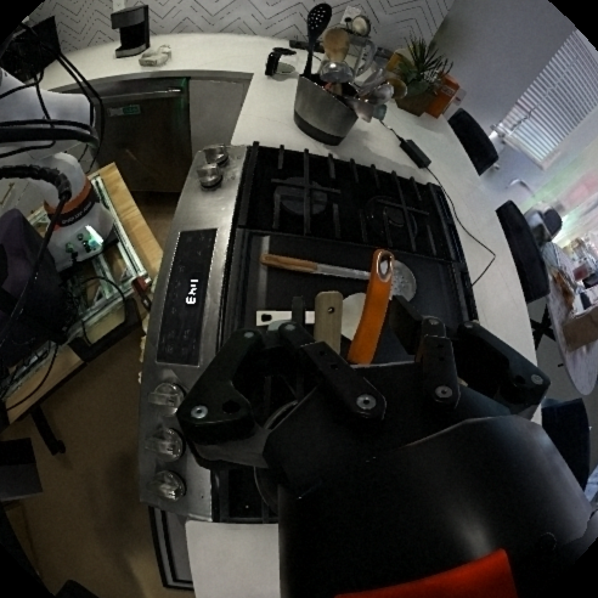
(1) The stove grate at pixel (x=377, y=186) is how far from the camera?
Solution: about 57.3 cm
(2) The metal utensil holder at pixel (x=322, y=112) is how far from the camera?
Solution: about 54.6 cm
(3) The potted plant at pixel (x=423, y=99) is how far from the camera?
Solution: about 78.9 cm
